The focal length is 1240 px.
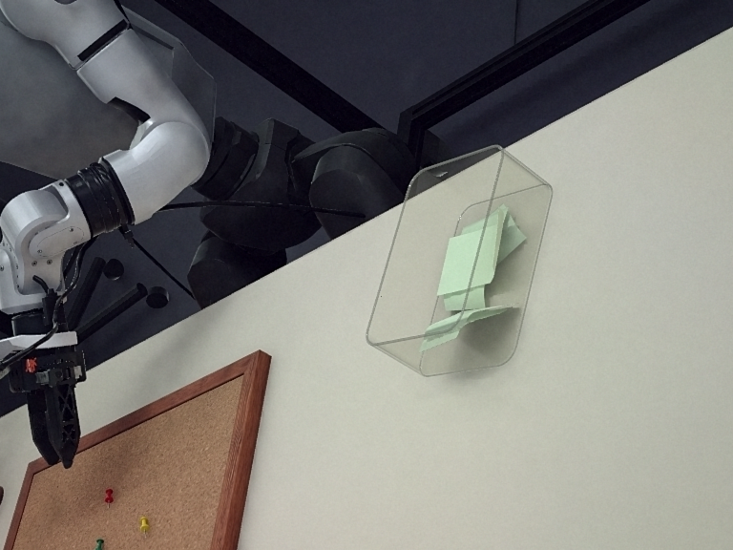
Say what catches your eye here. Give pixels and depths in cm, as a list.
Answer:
- clear box (502, 241): 86.2 cm

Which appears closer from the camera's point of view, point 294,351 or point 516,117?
point 294,351

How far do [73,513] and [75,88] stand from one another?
1.353ft

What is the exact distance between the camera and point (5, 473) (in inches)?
55.90

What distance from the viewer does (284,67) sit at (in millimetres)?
2246

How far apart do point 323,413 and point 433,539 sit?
19.6 centimetres

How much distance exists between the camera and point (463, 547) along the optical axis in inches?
31.61

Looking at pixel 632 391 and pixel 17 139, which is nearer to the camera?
pixel 632 391

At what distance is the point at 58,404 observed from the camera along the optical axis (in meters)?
1.11

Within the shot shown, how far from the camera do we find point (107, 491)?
116.6 centimetres

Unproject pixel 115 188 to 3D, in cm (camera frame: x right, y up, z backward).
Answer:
(-22.6, 7.8, -111.5)

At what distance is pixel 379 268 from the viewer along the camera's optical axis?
1035mm

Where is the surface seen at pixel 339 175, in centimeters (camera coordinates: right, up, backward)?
(-2.9, 10.4, -130.3)

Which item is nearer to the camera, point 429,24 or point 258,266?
point 258,266

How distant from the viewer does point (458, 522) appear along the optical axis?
0.82m

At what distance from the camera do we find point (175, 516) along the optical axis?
1.06 meters

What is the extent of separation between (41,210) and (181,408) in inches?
8.71

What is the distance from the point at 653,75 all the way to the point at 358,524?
0.38m
